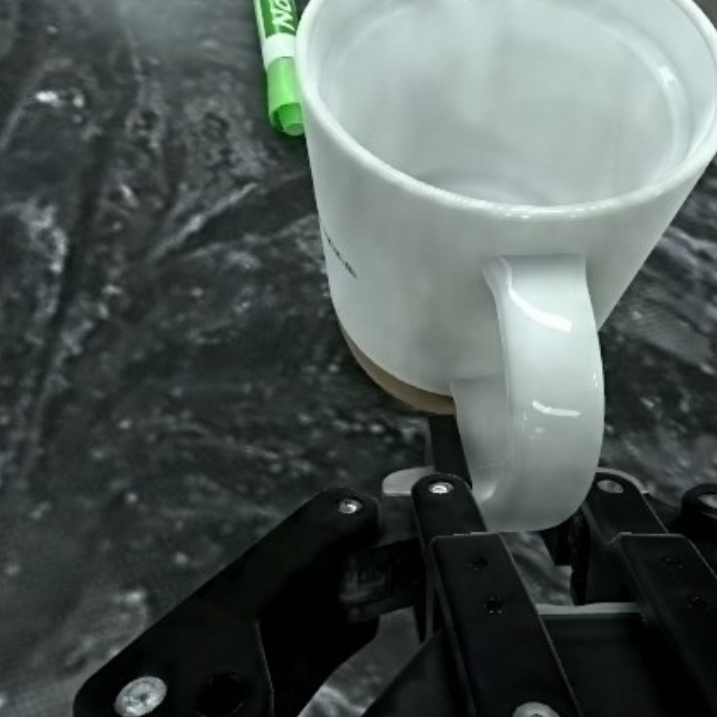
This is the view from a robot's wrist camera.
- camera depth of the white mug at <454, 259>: 11.2cm.
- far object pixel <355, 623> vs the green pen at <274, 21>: The green pen at <274, 21>.
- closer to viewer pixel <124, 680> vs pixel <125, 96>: Pixel <124, 680>.
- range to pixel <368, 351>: 17.3cm.
